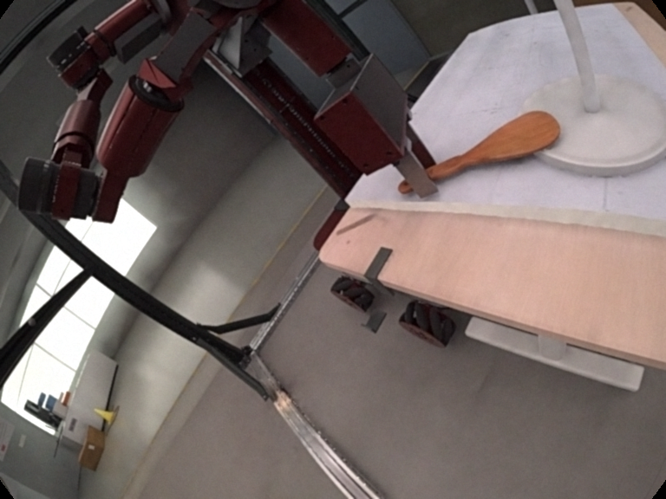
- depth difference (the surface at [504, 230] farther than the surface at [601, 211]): 86 millimeters.
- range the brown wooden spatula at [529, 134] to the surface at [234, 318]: 2049 millimeters.
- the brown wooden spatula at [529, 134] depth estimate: 236 millimeters.
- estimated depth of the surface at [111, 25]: 310 millimeters.
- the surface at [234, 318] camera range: 1938 millimeters.
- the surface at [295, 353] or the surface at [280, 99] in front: The surface at [280, 99].
